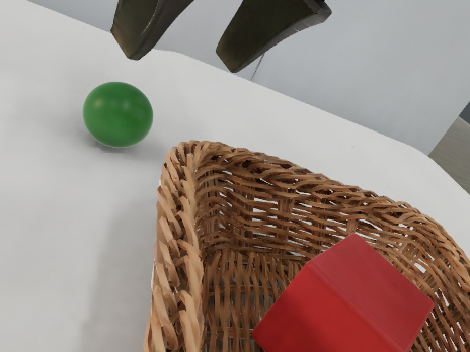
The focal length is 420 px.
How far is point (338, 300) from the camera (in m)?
0.160
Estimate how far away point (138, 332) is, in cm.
18.7
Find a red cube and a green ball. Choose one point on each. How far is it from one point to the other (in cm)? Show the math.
Red cube: at (362, 330), depth ~ 15.7 cm
Green ball: at (113, 118), depth ~ 26.5 cm
Difference in the image plane ~ 16.8 cm
Depth difference = 26.5 - 15.7 = 10.8 cm
Total distance = sqrt(difference in the image plane**2 + depth difference**2) = sqrt(16.8**2 + 10.8**2) = 20.0 cm
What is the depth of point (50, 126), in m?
0.275
